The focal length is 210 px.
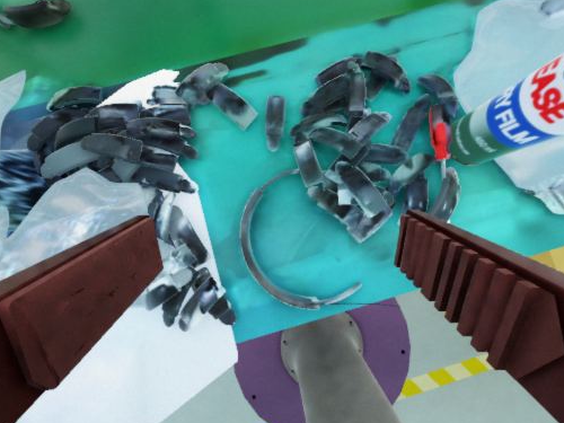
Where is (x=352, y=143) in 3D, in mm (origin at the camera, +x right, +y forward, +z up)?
(84, 256, 80)

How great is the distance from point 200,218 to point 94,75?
0.828 feet

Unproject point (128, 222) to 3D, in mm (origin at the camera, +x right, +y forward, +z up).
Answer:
(-50, 69, -4)

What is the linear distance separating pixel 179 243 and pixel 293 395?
675mm

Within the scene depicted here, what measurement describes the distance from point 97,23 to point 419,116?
46.4 cm

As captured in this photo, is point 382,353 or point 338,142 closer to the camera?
point 338,142

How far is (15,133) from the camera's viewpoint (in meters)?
0.27

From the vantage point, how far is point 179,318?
0.25m

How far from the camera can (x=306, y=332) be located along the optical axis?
23.57 inches

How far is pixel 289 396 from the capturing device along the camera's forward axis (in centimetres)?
64.6

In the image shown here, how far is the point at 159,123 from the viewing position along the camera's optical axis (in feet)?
0.85

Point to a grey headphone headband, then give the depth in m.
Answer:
(255, 195), 0.255 m

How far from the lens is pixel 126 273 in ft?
0.20

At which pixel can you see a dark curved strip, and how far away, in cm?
(122, 146), 24.2 cm

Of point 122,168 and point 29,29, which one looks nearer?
point 122,168

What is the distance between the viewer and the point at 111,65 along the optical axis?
29.8 cm

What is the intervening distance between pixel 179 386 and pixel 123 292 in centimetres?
27.8

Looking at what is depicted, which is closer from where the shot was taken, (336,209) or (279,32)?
(336,209)

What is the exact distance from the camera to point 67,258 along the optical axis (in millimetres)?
47
